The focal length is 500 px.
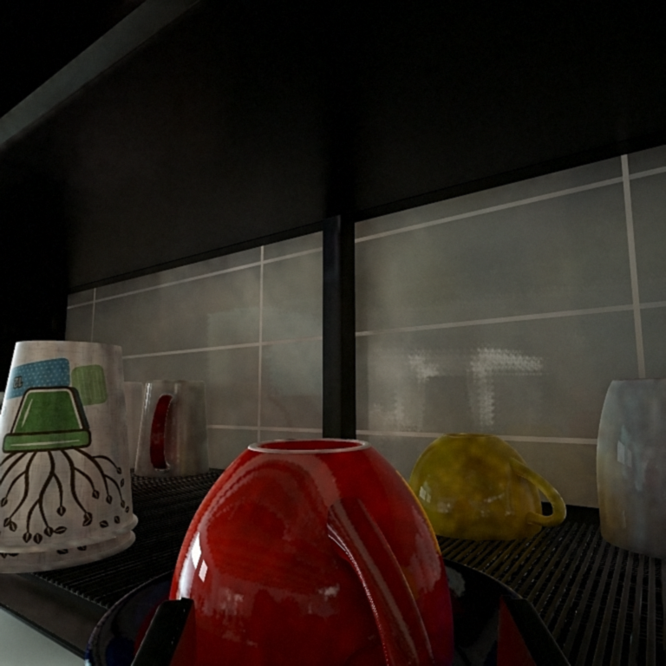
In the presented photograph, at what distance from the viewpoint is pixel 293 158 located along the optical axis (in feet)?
1.331

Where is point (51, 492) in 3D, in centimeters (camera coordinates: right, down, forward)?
(-15.2, 8.6, 26.9)

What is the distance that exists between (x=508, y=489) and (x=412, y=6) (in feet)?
0.931

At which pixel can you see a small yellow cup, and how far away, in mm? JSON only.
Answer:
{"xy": [453, 466], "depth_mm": 332}

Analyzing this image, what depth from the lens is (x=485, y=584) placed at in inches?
7.09

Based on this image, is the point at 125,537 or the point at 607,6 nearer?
the point at 607,6

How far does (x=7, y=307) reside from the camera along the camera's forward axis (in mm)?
881

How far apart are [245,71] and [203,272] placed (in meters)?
0.428

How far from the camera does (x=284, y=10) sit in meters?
0.251

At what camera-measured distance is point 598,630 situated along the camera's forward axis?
0.660 ft

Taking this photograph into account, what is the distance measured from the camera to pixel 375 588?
0.375 ft

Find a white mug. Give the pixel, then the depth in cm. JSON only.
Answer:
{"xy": [165, 404], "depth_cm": 56.3}

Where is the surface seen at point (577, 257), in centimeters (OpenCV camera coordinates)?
(20.2, -6.2, 41.1)

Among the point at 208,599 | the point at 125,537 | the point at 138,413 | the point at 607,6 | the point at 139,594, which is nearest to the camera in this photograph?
the point at 208,599

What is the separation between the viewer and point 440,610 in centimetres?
14.4

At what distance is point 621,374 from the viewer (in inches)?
15.09

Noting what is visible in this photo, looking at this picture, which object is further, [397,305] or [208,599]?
[397,305]

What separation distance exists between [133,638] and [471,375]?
14.10 inches

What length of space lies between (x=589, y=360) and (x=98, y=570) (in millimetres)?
370

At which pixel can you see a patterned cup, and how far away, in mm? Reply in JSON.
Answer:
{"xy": [72, 436], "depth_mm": 279}
